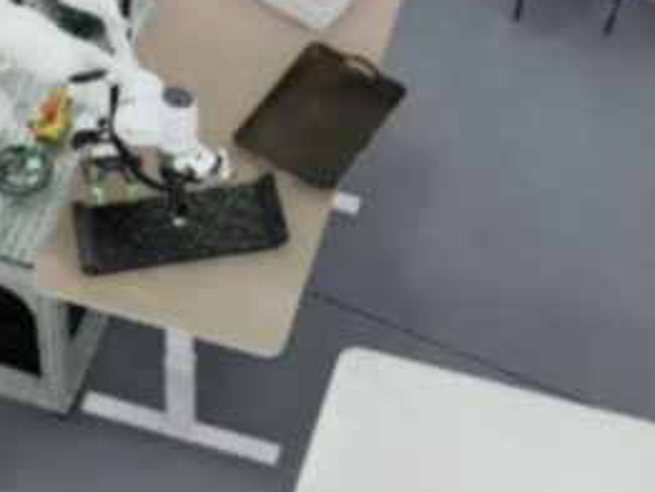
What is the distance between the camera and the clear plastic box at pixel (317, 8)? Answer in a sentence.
In this image, the depth of the clear plastic box at pixel (317, 8) is roughly 13.4 feet.

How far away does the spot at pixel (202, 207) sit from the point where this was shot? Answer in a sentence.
The depth of the spot at pixel (202, 207) is 12.6 feet.

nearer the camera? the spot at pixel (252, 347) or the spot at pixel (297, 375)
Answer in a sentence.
In the depth comparison of the spot at pixel (252, 347) and the spot at pixel (297, 375), the closer one is the spot at pixel (252, 347).

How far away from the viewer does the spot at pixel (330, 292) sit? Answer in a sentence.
The scene depth at the spot at pixel (330, 292) is 15.8 feet.

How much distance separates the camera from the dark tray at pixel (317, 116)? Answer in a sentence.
The dark tray at pixel (317, 116) appears at a camera distance of 13.3 feet.

